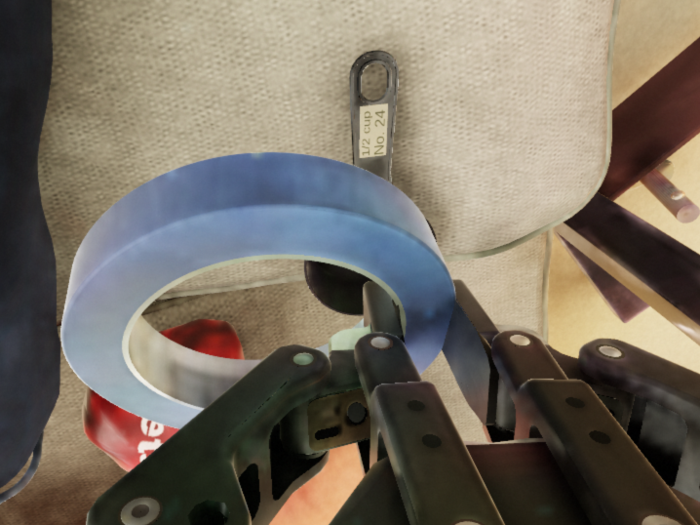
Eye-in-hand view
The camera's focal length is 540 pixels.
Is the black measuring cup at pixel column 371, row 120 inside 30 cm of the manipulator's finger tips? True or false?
true
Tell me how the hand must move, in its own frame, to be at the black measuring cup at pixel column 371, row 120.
right: 0.3 cm, up: 4.5 cm, forward: 13.1 cm
